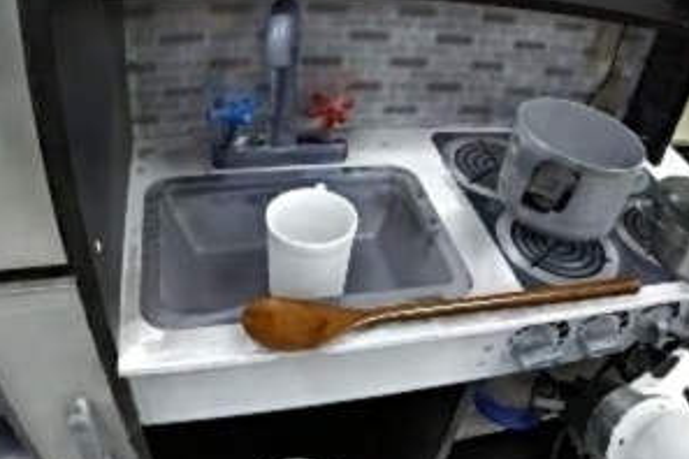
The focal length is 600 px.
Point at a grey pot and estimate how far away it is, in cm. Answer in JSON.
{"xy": [541, 186], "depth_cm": 43.9}
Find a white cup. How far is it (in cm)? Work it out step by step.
Position in the image: (314, 256)
Opposite edges: (269, 243), (352, 238)
Apparent size = √((352 − 269)² + (243 − 238)²) = 83 px
True size ≈ 6.3 cm
Distance from the camera = focal length × true size ÷ apparent size = 600 × 6.3 ÷ 83 = 45.5 cm
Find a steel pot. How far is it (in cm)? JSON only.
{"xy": [678, 258], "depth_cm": 50.0}
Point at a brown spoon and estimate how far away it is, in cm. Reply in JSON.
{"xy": [295, 318], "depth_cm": 40.3}
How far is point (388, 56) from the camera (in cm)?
56.9
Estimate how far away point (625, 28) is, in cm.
60.9
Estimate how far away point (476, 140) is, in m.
0.64
